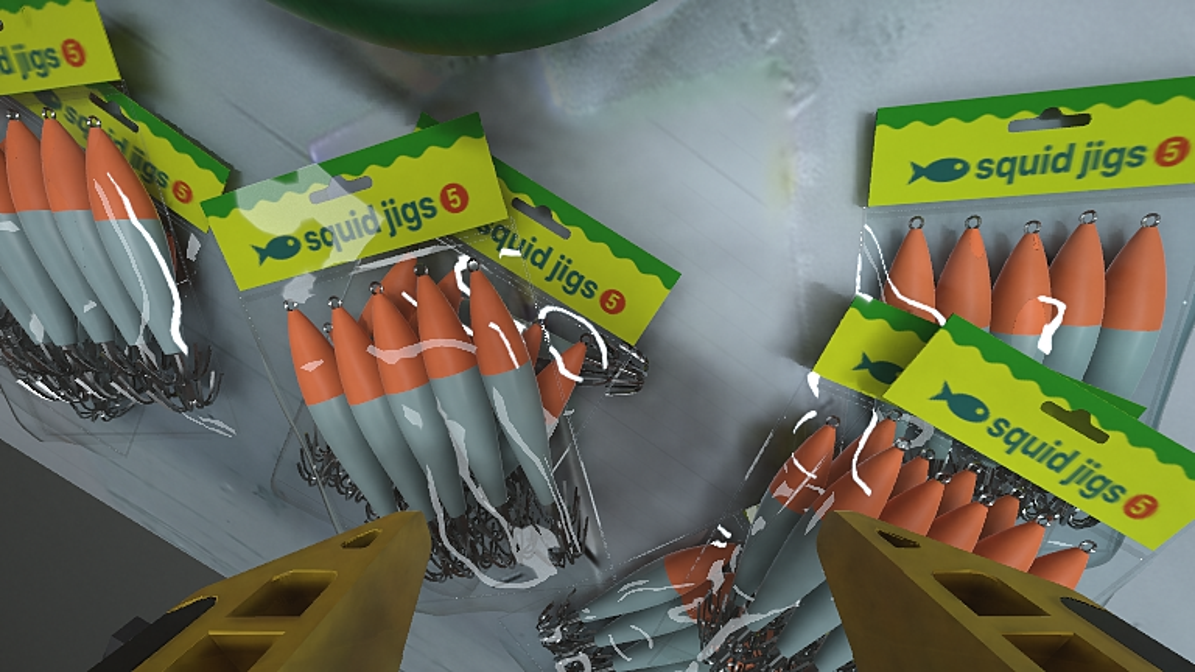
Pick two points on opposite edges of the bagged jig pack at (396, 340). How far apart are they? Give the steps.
True size ≈ 15.6 cm
Opposite edges: (337, 155), (484, 611)
Size in the image = sqrt((484 - 337)^2 + (611 - 155)^2) = 479 px
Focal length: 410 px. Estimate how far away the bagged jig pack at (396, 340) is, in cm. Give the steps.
Depth = focal length * true size / size in the image = 410 * 15.6 / 479 = 13.4 cm
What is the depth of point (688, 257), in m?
0.153
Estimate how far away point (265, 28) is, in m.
0.149
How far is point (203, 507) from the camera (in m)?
0.217
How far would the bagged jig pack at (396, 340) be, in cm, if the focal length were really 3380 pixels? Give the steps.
Depth = focal length * true size / size in the image = 3380 * 15.6 / 479 = 110.1 cm
